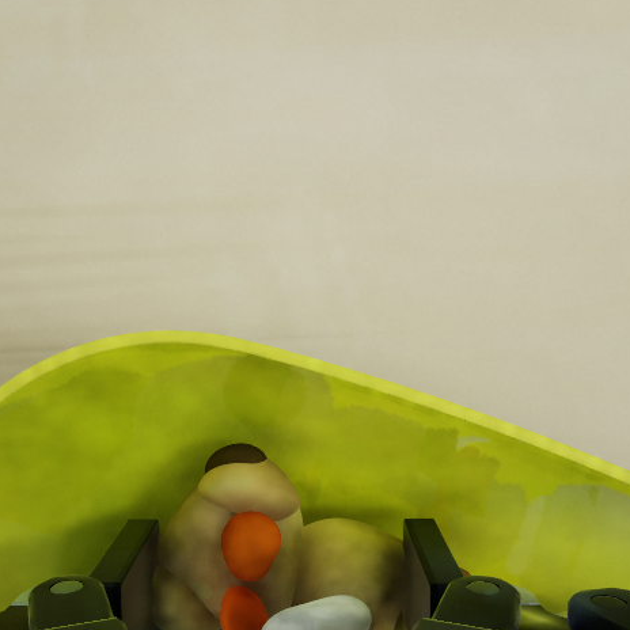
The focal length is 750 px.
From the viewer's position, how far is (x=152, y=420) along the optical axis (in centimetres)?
15.6

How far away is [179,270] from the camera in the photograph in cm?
20.9

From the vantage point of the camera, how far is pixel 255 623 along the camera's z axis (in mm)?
147

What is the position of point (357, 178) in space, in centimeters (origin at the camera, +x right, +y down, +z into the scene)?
(1.2, -3.9, 21.3)

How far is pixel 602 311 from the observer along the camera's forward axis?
21.1 centimetres

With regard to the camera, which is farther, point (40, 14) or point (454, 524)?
point (40, 14)

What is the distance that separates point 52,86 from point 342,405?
136 mm

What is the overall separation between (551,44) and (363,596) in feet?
0.53

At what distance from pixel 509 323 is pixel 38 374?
0.13 meters

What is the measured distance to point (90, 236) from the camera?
0.687 ft

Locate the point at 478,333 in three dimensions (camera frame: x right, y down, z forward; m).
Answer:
(0.046, 0.005, 0.209)

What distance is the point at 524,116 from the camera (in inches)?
8.50

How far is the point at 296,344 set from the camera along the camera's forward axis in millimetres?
208

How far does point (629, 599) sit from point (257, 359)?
0.07m

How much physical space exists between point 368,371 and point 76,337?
0.08 m

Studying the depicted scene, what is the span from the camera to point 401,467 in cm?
16.0

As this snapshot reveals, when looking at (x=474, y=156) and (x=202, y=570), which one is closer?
(x=202, y=570)

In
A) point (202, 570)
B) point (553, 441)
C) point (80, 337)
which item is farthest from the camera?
point (80, 337)

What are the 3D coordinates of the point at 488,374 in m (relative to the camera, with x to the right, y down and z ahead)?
(0.048, 0.016, 0.208)

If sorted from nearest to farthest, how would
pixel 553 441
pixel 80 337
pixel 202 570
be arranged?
pixel 553 441
pixel 202 570
pixel 80 337

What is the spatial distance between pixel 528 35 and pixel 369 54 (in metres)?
0.05

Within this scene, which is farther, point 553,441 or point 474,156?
point 474,156

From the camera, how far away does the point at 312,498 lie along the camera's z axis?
18.0cm
